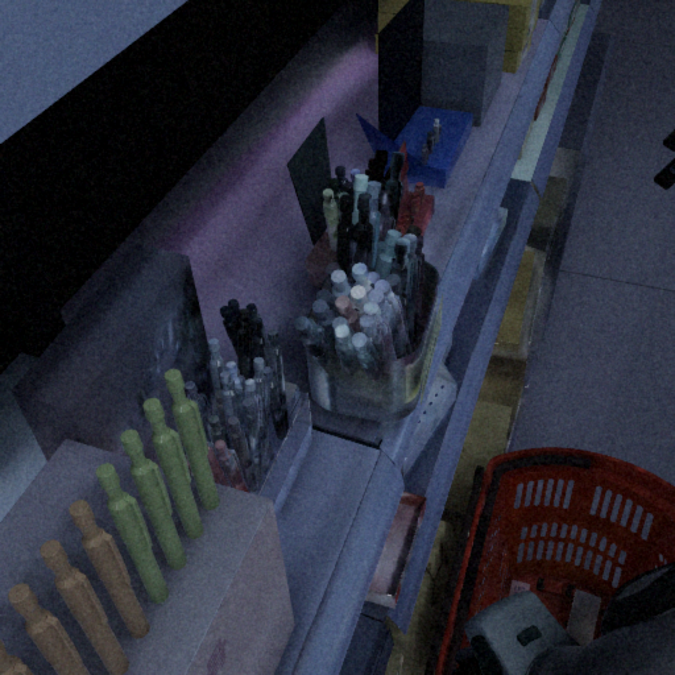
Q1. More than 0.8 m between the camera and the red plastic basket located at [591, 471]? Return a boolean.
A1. true

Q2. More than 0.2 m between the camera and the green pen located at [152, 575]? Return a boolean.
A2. true

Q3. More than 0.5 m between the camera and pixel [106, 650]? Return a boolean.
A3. false

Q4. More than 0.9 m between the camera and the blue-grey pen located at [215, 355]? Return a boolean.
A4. false

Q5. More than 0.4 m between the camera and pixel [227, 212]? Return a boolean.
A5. true

